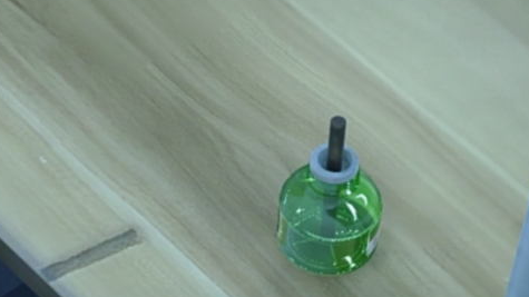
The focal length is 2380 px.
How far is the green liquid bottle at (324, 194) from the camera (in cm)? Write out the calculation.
Real size ~ 4.4 cm
Edge pixels: (279, 193), (380, 197)
Apparent size = sqrt((380 - 279)**2 + (197 - 193)**2) = 101 px
Distance from the camera = focal length * real size / apparent size = 2380 * 4.4 / 101 = 103.7 cm
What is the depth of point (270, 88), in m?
1.122
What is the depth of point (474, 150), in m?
1.104
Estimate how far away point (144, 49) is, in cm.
113.4
